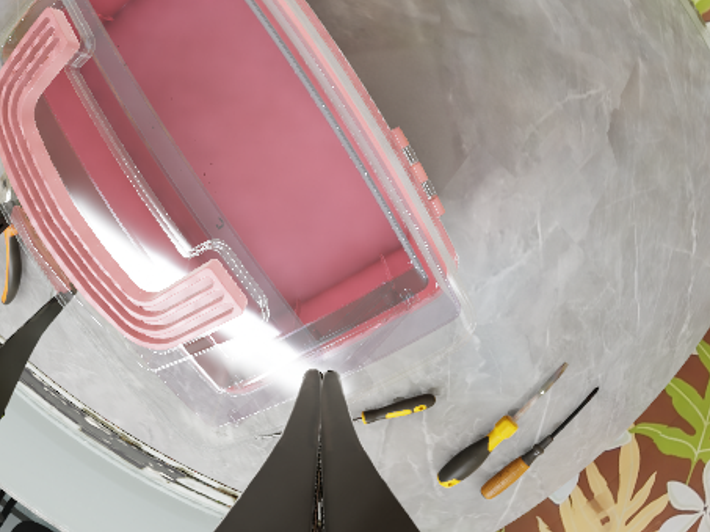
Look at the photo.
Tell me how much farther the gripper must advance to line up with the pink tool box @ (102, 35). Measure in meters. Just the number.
0.040

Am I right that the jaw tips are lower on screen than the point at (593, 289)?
yes

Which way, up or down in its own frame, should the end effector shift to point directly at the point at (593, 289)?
down

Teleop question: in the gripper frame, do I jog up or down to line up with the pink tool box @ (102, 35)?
up

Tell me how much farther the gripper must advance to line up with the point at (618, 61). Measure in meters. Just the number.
0.169

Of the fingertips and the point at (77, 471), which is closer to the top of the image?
the fingertips

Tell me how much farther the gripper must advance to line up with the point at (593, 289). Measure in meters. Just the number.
0.127

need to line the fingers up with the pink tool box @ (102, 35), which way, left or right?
left

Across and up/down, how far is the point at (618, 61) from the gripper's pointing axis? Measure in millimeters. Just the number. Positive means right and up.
233, 110

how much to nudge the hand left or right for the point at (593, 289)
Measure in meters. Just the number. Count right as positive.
0.238

